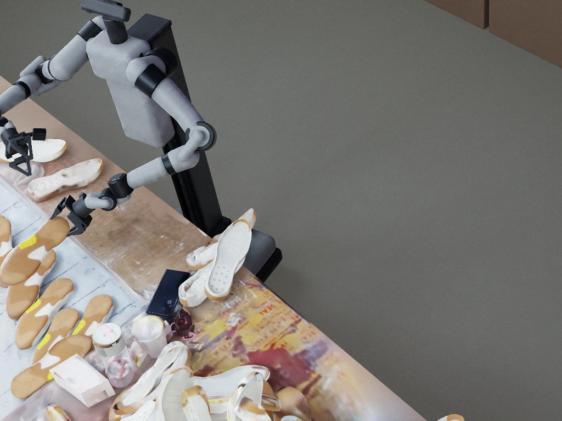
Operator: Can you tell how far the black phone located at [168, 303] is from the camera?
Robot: 285 cm
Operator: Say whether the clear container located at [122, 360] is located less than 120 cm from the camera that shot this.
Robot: no
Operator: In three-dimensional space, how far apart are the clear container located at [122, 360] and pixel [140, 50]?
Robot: 96 cm
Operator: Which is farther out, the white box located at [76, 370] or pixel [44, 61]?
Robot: pixel [44, 61]
